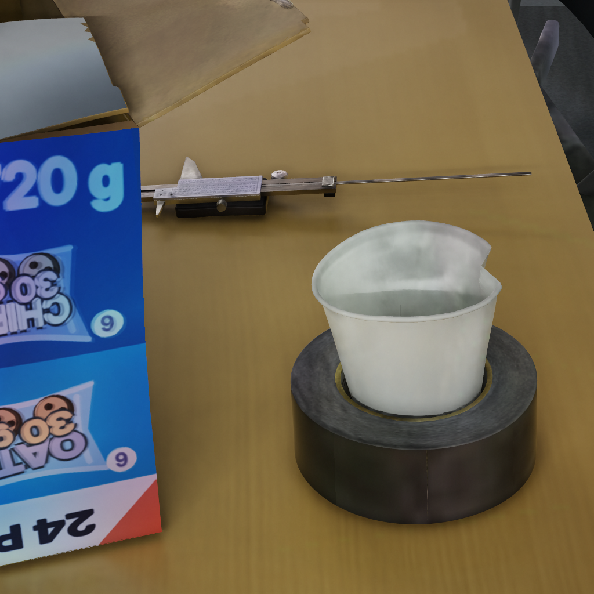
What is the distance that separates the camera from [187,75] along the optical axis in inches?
30.74

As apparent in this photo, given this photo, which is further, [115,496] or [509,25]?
[509,25]

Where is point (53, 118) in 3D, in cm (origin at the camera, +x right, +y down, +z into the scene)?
(-10.3, -7.6, 76.1)

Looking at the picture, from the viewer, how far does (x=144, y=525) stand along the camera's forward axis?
0.883 metres

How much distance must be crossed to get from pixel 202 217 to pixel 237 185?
0.031m

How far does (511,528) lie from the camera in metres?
0.887

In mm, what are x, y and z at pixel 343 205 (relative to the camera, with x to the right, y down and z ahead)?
(30, -60, 1166)

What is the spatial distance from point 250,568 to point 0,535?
0.121 metres

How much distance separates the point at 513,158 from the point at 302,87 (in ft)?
0.607

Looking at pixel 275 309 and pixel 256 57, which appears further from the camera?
pixel 275 309

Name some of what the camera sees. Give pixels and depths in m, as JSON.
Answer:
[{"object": "grey metal caliper", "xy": [221, 194], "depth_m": 1.153}, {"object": "paper cup", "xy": [395, 340], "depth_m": 0.864}]

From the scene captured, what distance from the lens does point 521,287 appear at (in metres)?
1.075

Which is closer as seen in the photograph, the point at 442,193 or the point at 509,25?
the point at 442,193

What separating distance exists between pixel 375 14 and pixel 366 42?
0.054 m

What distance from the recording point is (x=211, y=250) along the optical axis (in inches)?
44.21

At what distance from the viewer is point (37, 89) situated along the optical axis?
2.543 ft

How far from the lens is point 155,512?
880 millimetres

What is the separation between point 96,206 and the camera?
2.558 ft
